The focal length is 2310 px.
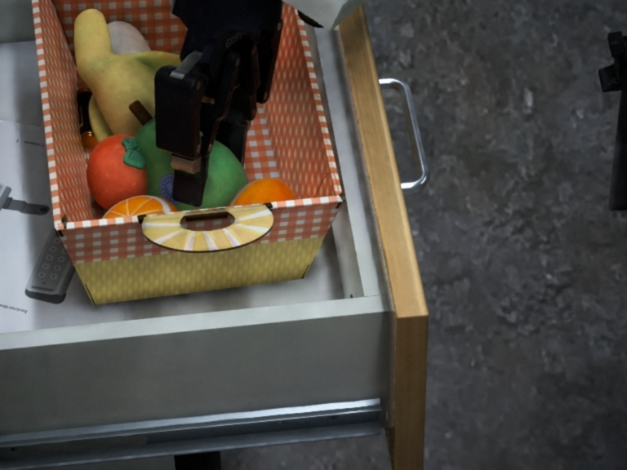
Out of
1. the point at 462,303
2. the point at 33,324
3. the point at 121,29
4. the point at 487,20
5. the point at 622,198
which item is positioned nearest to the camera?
the point at 33,324

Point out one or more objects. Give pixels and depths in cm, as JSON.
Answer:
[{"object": "red fruit plush toy", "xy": [114, 165], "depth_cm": 150.8}]

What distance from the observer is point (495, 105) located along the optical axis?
268.5cm

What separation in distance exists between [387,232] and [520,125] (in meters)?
1.305

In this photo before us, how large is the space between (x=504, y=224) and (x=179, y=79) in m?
1.170

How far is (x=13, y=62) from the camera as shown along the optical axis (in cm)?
166.8

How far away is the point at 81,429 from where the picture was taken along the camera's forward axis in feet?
4.642

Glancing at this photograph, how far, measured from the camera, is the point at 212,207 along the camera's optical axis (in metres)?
1.495

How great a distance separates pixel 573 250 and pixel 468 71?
1.014 ft

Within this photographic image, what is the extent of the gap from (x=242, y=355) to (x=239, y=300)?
12.4cm

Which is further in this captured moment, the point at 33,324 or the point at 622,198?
the point at 622,198

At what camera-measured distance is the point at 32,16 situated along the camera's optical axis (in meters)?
1.668

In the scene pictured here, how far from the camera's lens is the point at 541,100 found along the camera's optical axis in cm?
269.0

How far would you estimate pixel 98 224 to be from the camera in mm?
1411

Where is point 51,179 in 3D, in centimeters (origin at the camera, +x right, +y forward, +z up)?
(-16.3, 143.7, 3.4)

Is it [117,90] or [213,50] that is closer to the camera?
[213,50]

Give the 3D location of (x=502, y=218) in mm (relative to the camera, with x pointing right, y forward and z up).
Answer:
(209, 2558, 19)

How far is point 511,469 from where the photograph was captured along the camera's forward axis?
2.315 meters
